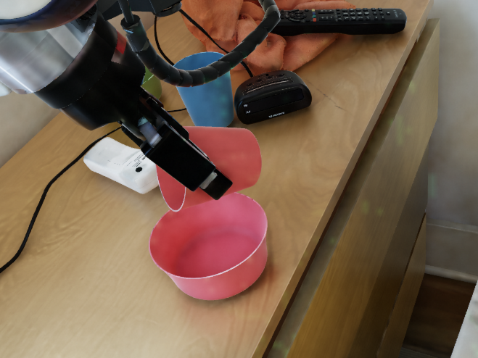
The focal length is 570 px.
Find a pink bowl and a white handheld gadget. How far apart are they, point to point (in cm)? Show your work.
Pink bowl: at (216, 249), depth ≈ 60.2 cm
White handheld gadget: at (133, 171), depth ≈ 66.7 cm
Gap across the image ≈ 13.5 cm
Depth gap = 66.7 - 60.2 = 6.5 cm
Distance = √(gap across the image² + depth gap²) = √(13.5² + 6.5²) = 15.0 cm
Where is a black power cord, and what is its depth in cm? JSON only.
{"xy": [12, 260], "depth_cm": 65.6}
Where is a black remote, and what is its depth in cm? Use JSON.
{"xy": [392, 19], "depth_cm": 83.6}
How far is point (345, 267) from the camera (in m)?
0.681
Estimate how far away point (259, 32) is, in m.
0.438
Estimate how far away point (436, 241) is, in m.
1.388
